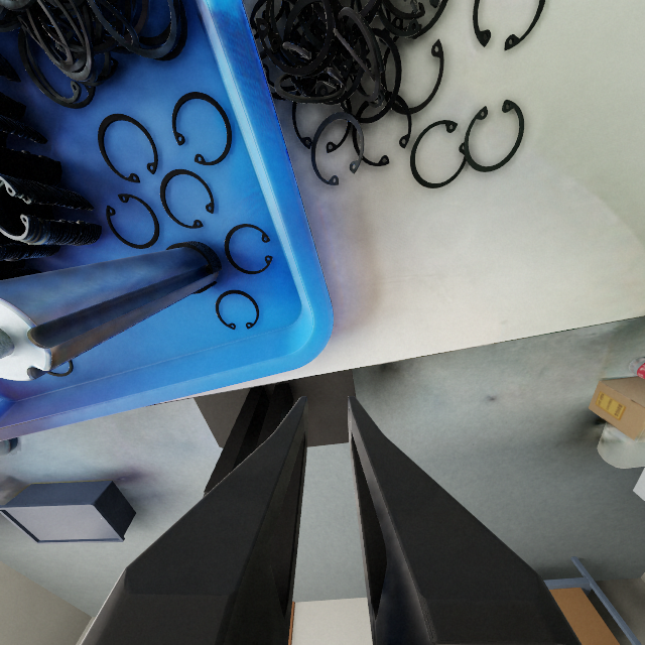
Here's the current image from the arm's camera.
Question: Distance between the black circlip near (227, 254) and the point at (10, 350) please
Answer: Around 12.2 centimetres.

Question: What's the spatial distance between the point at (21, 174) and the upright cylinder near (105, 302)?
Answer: It comes to 13.7 centimetres.

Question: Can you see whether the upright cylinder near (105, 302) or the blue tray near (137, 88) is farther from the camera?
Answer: The blue tray, by depth.

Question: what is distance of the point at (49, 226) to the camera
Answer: Maybe 13.9 centimetres.

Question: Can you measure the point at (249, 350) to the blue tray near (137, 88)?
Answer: Around 17.8 centimetres.

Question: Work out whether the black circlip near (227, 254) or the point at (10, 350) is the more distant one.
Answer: The farther one is the black circlip near (227, 254).

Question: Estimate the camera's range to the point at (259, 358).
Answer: Maybe 17.9 centimetres.

